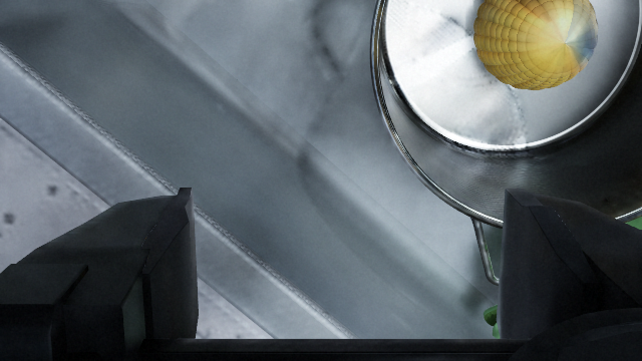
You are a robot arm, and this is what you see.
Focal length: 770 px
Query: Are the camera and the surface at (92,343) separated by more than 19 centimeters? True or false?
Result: False.
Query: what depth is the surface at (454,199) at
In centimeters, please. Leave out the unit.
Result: 19.9
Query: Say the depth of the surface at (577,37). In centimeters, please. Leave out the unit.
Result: 20.9
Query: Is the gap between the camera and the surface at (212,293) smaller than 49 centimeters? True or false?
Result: True.
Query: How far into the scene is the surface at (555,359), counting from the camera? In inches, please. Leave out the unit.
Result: 2.8
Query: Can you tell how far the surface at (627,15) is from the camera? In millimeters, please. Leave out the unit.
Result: 246
